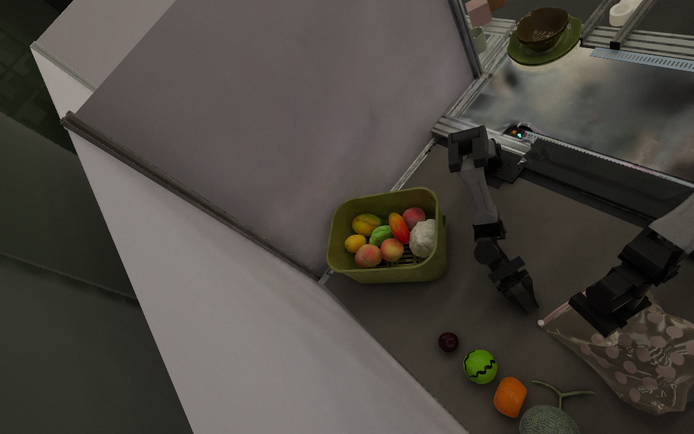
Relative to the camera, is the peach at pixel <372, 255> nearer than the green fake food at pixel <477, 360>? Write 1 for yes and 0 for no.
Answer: 0
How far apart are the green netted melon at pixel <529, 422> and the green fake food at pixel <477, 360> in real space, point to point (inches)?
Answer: Around 6.9 inches.
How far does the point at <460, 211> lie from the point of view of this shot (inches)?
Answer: Around 51.4 inches.
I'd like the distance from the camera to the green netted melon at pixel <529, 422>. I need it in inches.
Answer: Looks like 33.5 inches.
